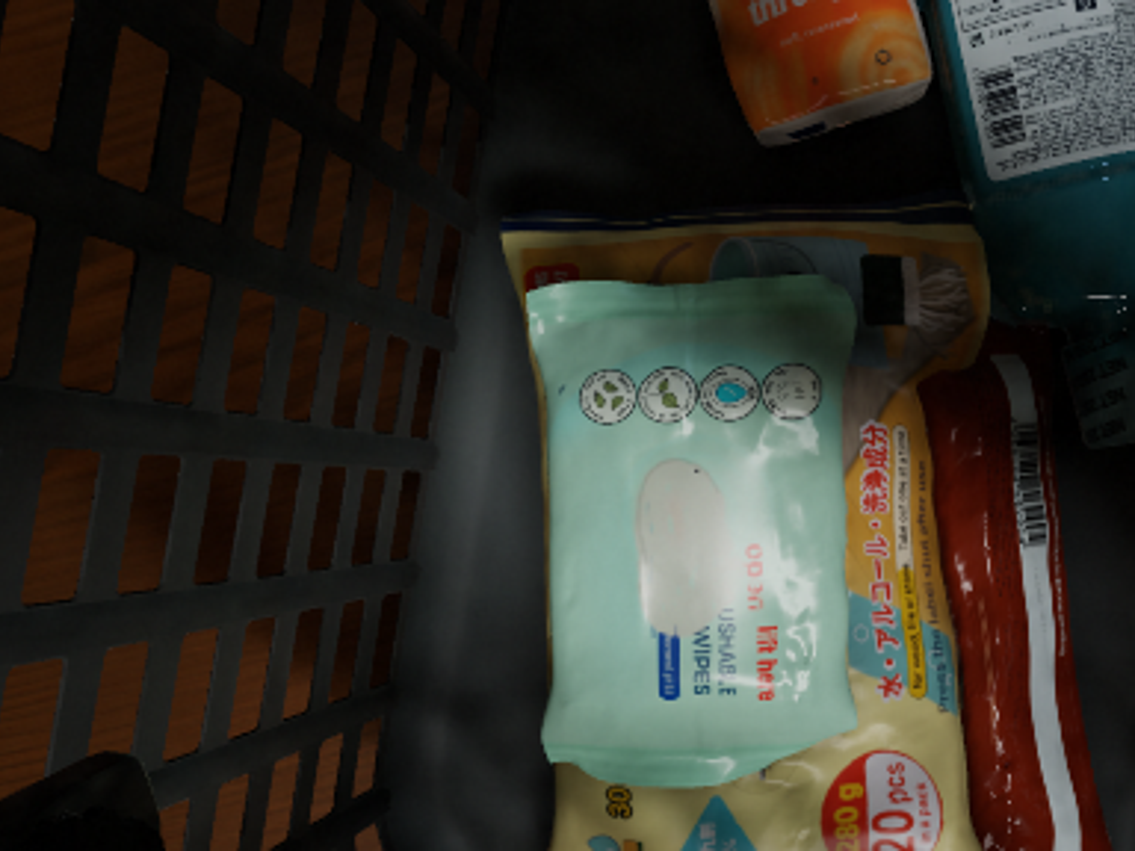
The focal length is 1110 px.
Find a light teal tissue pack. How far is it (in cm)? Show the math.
Position in the image: (634, 382)
Opposite edges: (690, 284), (705, 785)
Span in pixels = √((705 − 690)² + (785 − 284)²) = 501 px
Physical span ≈ 13.0 cm
Distance from the camera = focal length × physical span ÷ span in pixels = 1110 × 13.0 ÷ 501 = 28.8 cm
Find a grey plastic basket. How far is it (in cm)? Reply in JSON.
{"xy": [648, 72], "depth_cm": 35.0}
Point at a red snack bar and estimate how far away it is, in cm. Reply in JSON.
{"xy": [1018, 681], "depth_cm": 30.4}
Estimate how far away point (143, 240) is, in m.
0.196
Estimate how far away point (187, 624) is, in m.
0.225
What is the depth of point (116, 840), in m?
0.089
